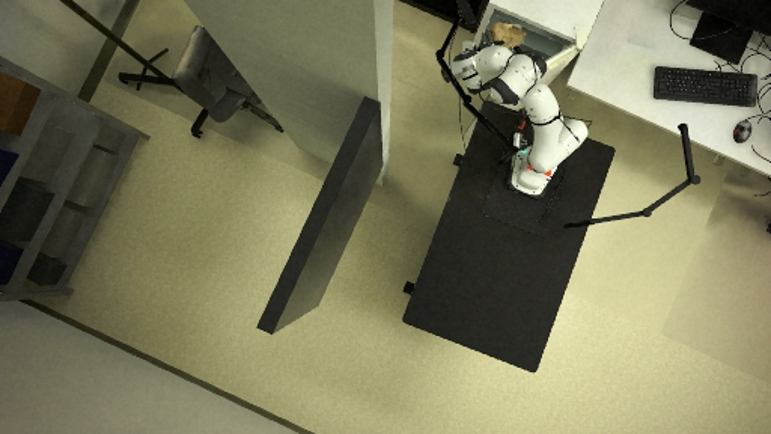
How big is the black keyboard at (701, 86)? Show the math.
Physical size ~ 48.7 cm
Opposite edges: (653, 82), (757, 91)
Size in the image = sqrt((757 - 653)**2 + (91 - 82)**2) = 104 px
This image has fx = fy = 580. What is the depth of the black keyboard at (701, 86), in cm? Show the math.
Distance = focal length * physical size / size in the image = 580 * 48.7 / 104 = 271.6 cm
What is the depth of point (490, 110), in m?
2.63
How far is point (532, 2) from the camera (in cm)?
266.3
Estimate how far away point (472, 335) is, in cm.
255.4
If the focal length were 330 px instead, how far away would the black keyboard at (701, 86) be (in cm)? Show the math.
Distance = focal length * physical size / size in the image = 330 * 48.7 / 104 = 154.5 cm
